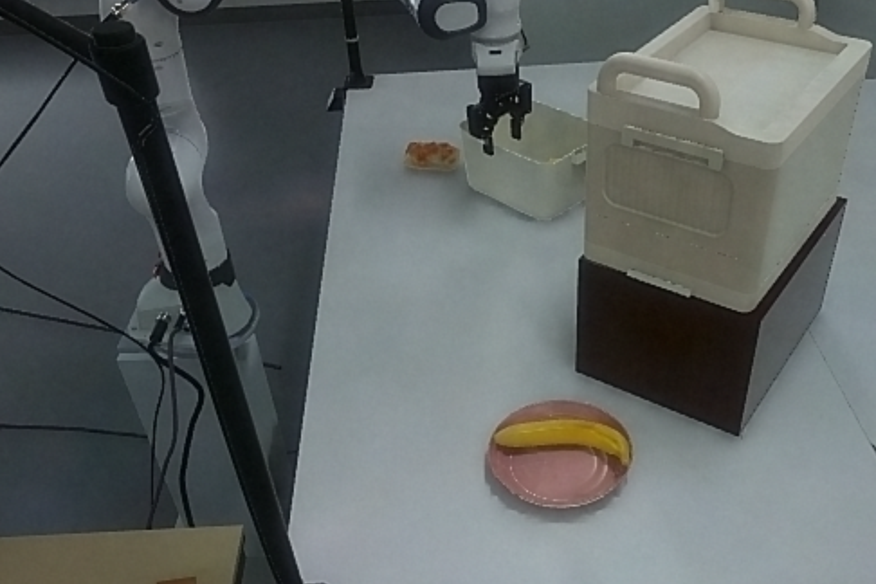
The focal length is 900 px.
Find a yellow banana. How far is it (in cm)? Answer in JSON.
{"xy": [575, 433], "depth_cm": 124.0}
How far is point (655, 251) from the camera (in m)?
1.17
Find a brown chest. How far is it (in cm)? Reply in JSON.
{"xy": [745, 350], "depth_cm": 117.8}
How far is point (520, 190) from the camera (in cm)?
169.7
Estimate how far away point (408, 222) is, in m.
1.73
